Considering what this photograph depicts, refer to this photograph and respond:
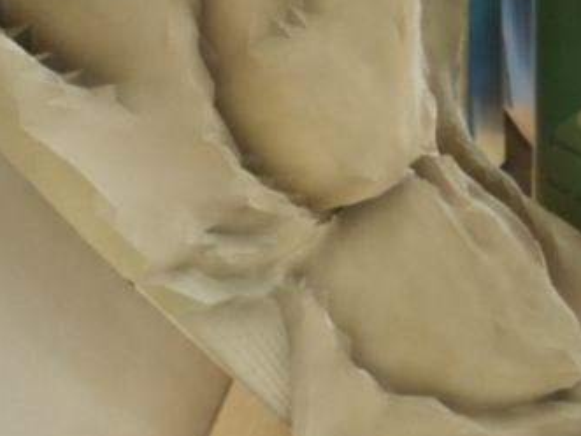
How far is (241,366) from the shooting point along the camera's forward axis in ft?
0.372

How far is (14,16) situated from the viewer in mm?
84

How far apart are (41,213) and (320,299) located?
0.085m

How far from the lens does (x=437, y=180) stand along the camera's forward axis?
12.6 centimetres

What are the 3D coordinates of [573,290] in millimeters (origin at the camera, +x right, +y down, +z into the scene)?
(100, 26, 150)

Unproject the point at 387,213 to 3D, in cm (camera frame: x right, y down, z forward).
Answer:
(2.7, -0.1, 12.0)

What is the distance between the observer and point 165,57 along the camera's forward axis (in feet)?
0.270

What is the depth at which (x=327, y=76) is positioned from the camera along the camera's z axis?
8.9cm

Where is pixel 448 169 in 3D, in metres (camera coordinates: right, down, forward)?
(0.046, -0.014, 0.127)

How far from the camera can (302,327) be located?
4.79 inches

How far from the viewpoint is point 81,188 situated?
84 mm

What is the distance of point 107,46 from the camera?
0.083m

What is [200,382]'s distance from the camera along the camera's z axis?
22.2 centimetres
